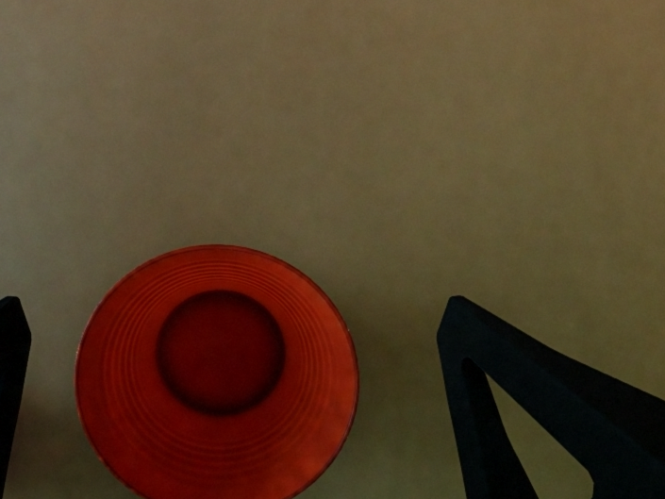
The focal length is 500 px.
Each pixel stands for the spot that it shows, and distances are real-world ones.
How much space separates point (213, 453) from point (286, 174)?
0.399 feet

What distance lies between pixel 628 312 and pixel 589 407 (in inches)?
8.92

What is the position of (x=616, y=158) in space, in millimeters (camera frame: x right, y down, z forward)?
(169, -46, 261)

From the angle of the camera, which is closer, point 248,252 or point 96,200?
point 248,252

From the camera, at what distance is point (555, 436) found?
0.076 meters

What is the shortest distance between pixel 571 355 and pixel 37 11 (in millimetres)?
329

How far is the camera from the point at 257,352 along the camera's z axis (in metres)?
0.208

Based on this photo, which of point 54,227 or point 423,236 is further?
point 423,236

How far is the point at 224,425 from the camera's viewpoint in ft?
0.619

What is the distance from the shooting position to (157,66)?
213 mm

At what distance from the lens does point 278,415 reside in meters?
0.179

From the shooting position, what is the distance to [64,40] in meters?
0.204

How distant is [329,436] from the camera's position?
0.139 metres

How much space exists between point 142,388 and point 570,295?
0.684 ft

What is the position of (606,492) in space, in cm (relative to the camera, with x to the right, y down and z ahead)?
(4.2, 3.6, 6.2)

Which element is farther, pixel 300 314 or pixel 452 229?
pixel 452 229

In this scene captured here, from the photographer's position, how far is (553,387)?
7.8 centimetres
